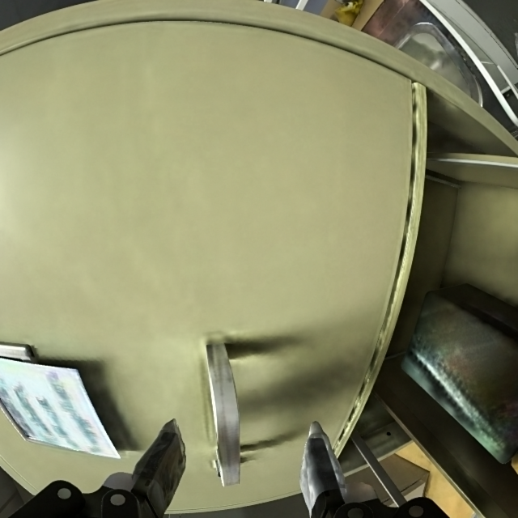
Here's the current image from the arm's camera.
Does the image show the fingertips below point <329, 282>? yes
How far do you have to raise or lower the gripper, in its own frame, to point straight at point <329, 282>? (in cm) 7.4 centimetres up
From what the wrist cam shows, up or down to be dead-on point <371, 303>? up
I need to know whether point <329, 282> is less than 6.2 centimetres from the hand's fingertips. no
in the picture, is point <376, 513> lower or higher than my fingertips lower
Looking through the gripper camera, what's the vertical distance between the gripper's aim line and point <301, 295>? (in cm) 6.9 centimetres up
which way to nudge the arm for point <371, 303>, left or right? right
